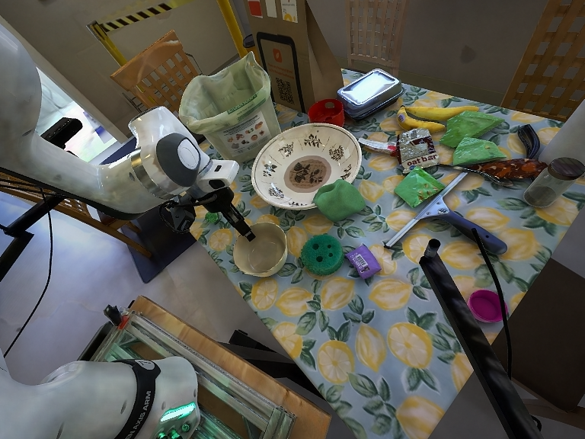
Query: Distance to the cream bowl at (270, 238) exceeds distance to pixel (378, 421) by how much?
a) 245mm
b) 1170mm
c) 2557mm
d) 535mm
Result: a) 245mm
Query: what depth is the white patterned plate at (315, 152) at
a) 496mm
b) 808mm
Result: b) 808mm
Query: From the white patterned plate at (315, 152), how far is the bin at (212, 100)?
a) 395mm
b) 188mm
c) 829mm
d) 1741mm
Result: a) 395mm
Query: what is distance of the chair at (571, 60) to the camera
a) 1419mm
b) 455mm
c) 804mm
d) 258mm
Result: c) 804mm
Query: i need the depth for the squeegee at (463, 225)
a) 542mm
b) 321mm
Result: a) 542mm
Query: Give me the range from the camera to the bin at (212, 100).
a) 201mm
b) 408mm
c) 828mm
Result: c) 828mm
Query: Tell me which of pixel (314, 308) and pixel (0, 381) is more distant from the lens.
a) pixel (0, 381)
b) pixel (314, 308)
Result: b) pixel (314, 308)
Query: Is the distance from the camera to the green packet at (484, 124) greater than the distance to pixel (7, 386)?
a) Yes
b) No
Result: a) Yes
